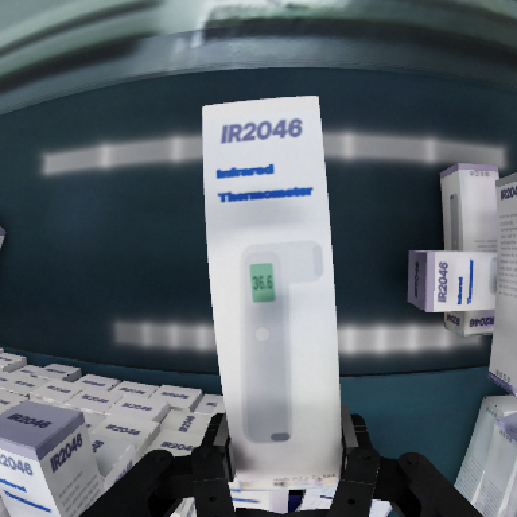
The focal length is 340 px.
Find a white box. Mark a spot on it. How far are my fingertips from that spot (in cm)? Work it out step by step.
Where the fingertips would meet: pixel (287, 425), depth ≈ 15.7 cm
White box: pixel (260, 283), depth ≈ 12.8 cm
Ahead = object depth − fingertip depth = 12.8 − 15.7 = -2.9 cm
Right of the fingertips ≈ -0.9 cm
Down from the fingertips ≈ -7.4 cm
Straight-line distance = √(ahead² + right² + down²) = √((-2.9)² + (-0.9)² + (-7.4)²) = 8.0 cm
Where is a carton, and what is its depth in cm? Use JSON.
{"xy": [498, 473], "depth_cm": 26.9}
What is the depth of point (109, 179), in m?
0.35
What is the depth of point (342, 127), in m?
0.34
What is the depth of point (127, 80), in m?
0.34
